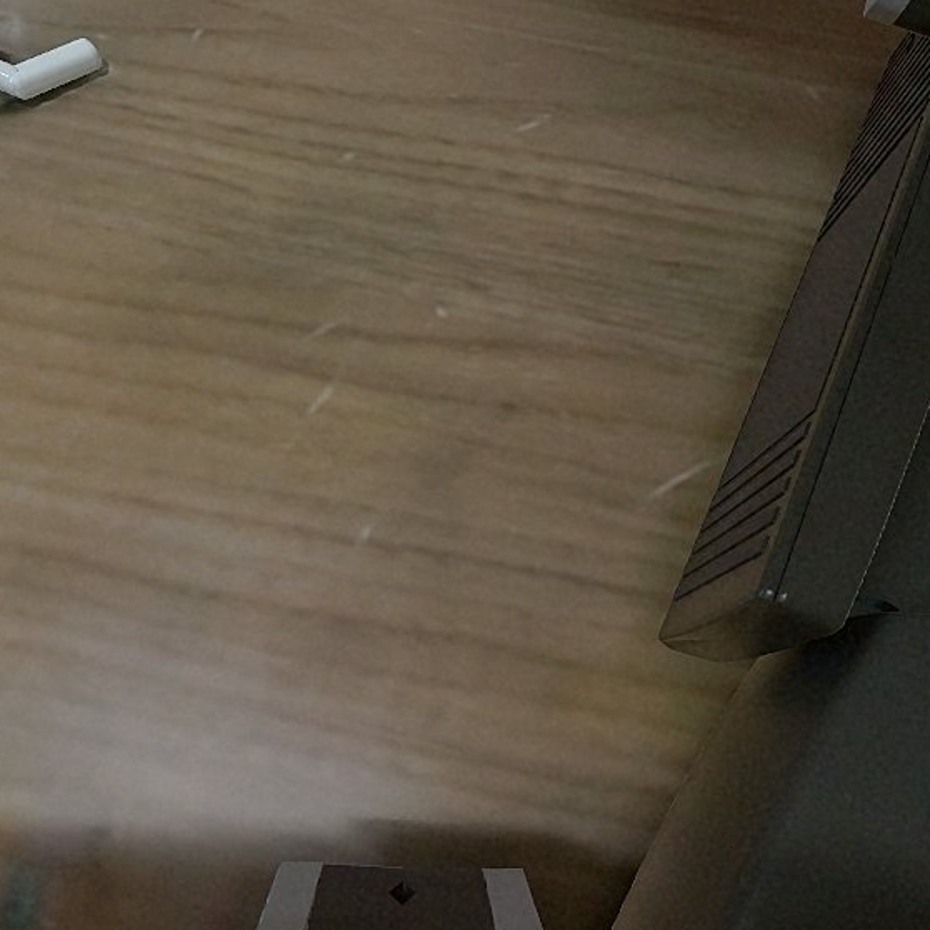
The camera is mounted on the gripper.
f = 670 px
The end effector reaches the point at (639, 397) with its fingertips after moving 45 millimetres right, 72 millimetres up and 44 millimetres forward.
The gripper's remaining advance to be level with the point at (615, 810) is 20 millimetres.
Measured from the fingertips in the gripper frame, the point at (24, 289) lies 76 millimetres left, 94 millimetres up and 51 millimetres forward.
In the photo, the point at (615, 810) is found to the right of the gripper.
The vertical component of the point at (615, 810)'s offset from the gripper axis, in the wrist image, is 4 millimetres up.
